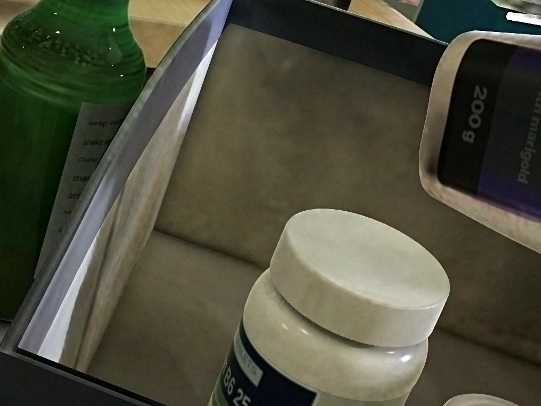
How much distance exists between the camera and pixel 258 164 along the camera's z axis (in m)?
0.441

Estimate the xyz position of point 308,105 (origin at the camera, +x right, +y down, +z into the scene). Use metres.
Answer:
(0.015, -0.039, 0.431)

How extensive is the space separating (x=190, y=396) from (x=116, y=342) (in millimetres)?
34

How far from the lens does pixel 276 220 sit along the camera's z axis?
0.450m

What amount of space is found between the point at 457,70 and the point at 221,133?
0.122 meters

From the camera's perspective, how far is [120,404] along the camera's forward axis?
0.169 metres

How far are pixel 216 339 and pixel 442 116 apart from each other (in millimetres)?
121

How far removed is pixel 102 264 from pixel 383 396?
0.280 feet

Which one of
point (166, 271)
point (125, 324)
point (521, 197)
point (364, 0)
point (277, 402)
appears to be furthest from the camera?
point (364, 0)

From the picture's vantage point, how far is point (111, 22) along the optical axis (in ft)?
1.101

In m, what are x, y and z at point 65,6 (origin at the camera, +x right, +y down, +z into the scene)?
(-0.064, -0.061, 0.331)

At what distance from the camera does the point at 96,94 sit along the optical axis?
1.096 feet

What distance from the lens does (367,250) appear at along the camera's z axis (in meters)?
0.287

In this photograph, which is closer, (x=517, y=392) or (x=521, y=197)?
(x=521, y=197)

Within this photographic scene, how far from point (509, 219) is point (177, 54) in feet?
0.381

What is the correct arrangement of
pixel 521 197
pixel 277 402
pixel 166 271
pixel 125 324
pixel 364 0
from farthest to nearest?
pixel 364 0, pixel 166 271, pixel 125 324, pixel 521 197, pixel 277 402

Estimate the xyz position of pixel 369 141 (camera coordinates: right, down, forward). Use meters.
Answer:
(0.040, -0.025, 0.436)

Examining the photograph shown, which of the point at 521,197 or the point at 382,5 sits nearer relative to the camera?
the point at 521,197

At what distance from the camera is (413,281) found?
0.280 m

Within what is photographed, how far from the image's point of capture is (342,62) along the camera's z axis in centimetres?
42.4

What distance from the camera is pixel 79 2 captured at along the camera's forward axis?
0.330 meters

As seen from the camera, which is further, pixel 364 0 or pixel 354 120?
pixel 364 0

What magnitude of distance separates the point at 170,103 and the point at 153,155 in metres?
0.018
